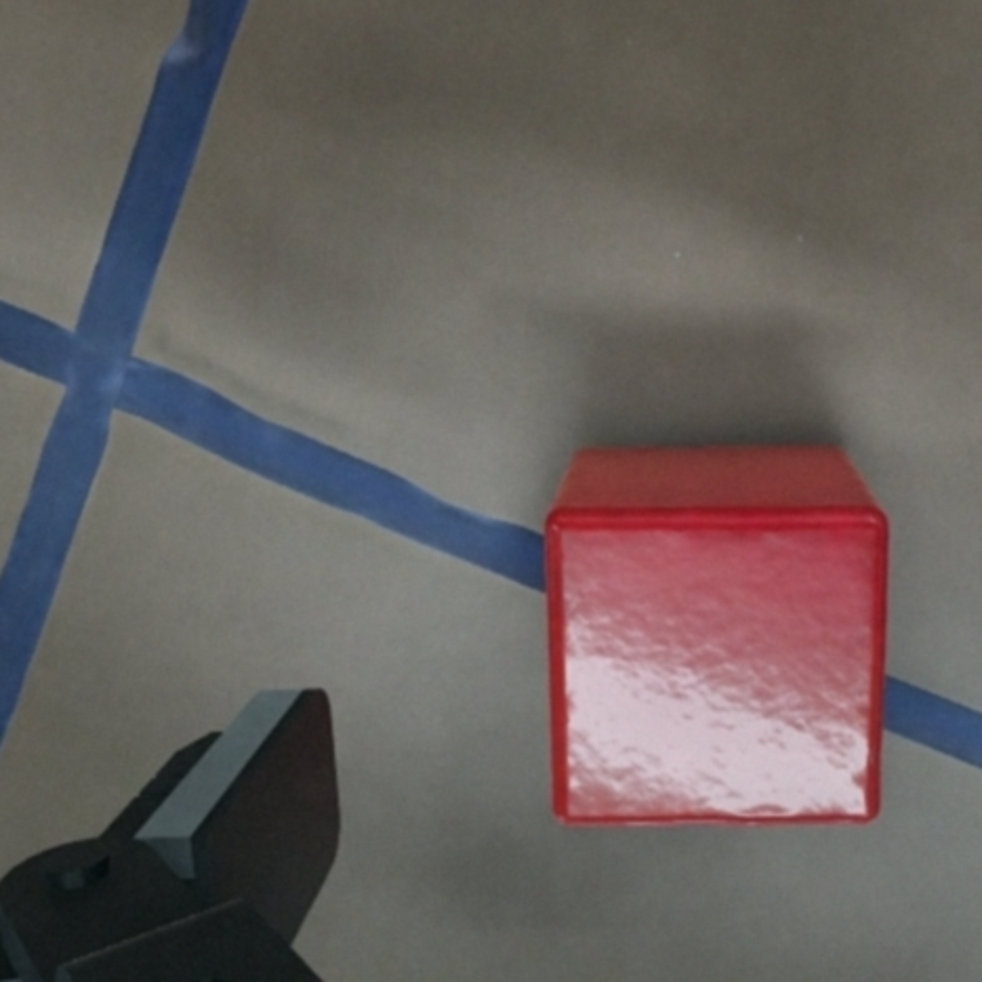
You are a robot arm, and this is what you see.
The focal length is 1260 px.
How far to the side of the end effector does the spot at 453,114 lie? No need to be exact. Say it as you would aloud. Left: four centimetres.
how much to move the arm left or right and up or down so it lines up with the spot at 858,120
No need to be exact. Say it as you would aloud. Right: three centimetres, up: eight centimetres.
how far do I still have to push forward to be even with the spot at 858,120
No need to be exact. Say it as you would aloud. Eight centimetres.
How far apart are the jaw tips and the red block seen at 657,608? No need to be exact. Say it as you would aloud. Three centimetres.
